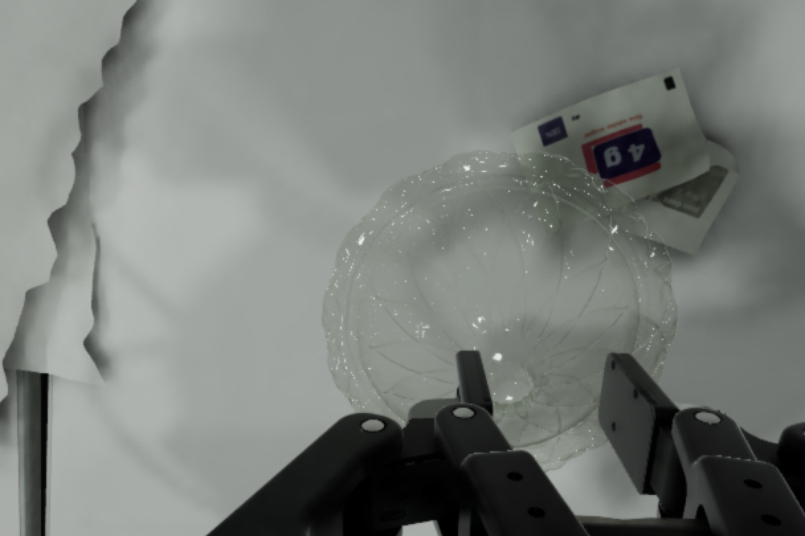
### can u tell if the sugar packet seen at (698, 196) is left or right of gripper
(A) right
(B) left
(A)

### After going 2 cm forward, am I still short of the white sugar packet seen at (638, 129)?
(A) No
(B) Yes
(B)

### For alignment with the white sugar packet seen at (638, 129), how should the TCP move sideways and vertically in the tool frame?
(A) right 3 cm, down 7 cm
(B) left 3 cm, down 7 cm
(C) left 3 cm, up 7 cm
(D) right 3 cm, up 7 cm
(D)

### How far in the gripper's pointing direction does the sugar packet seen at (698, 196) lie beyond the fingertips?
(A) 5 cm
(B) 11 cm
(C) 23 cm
(A)

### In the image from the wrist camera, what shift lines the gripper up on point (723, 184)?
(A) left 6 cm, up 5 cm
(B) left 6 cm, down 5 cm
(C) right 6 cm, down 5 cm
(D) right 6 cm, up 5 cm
(D)

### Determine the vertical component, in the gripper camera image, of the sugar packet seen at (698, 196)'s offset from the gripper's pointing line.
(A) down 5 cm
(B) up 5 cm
(B)

